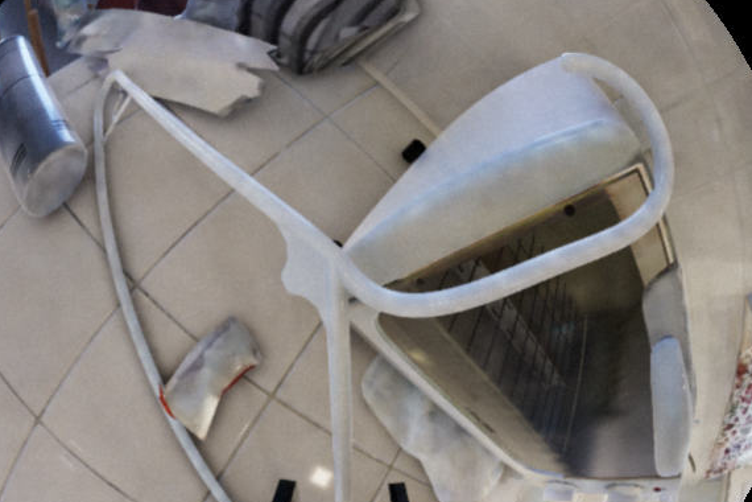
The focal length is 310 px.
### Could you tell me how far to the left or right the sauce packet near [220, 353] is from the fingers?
7.3 cm to the left

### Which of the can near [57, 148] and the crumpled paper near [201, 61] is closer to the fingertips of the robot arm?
the can

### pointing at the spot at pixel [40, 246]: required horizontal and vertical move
19.3 cm to the left / 11.0 cm up

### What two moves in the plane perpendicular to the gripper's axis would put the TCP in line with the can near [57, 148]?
15.2 cm to the left / 16.1 cm up

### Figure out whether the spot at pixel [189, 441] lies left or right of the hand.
left

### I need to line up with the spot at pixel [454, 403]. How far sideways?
7.7 cm to the right

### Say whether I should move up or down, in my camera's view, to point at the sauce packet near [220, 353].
up

